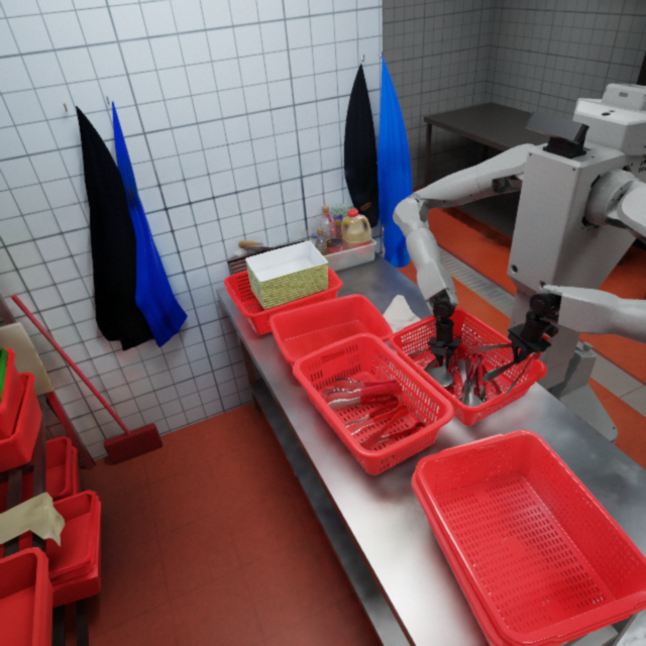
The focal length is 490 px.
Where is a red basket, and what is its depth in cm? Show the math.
Location: (334, 368)
Edge pixels: (334, 343), (419, 451)
Apparent size = sqrt((419 - 334)^2 + (451 - 343)^2) = 137 px
Actual size ≈ 45.3 cm
Depth = focal length * actual size / apparent size = 490 * 45.3 / 137 = 162.0 cm
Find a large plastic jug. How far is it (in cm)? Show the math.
Location: (356, 236)
Edge pixels: (353, 217), (358, 247)
Apparent size = sqrt((358 - 353)^2 + (247 - 217)^2) = 30 px
Actual size ≈ 14.6 cm
Depth = focal length * actual size / apparent size = 490 * 14.6 / 30 = 238.5 cm
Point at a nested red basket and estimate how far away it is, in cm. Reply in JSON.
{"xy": [528, 445], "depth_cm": 122.9}
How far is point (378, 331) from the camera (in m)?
1.847
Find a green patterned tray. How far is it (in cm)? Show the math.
Location: (304, 255)
Edge pixels: (252, 271), (318, 252)
Apparent size = sqrt((318 - 252)^2 + (271 - 252)^2) = 69 px
Actual size ≈ 29.1 cm
Depth = focal length * actual size / apparent size = 490 * 29.1 / 69 = 206.7 cm
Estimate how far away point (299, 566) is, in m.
2.010
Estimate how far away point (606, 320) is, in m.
1.174
